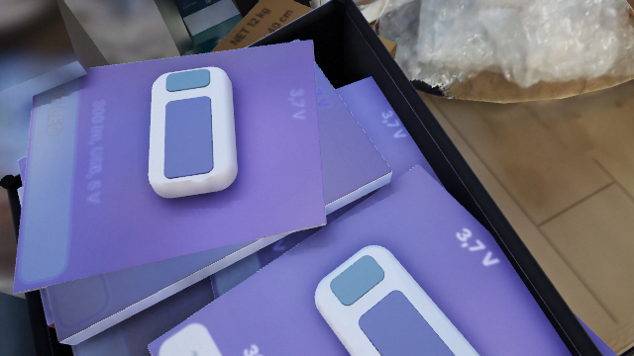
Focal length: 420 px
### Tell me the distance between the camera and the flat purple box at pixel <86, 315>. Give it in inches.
about 8.8 inches

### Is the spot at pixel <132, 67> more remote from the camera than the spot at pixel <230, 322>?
yes

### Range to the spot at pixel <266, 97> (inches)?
about 11.1 inches

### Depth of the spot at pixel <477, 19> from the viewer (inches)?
about 44.0 inches

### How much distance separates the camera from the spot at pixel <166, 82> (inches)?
about 10.8 inches

